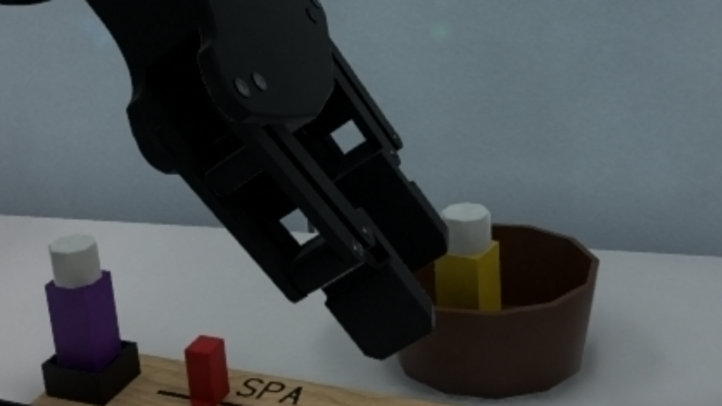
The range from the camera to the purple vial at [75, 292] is 48 cm.
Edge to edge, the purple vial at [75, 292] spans 3 cm.
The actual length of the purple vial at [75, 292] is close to 6 cm.
